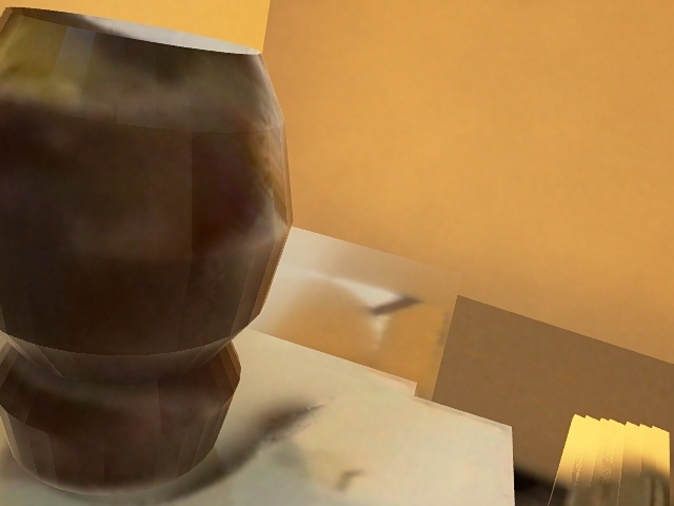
Point column 138, row 346 appears at a camera distance of 125 millimetres.
Point column 103, row 212 appears at a camera distance of 110 millimetres.
Point column 39, row 42 appears at a camera distance of 109 millimetres.
Point column 99, row 212 appears at a camera distance of 110 millimetres.
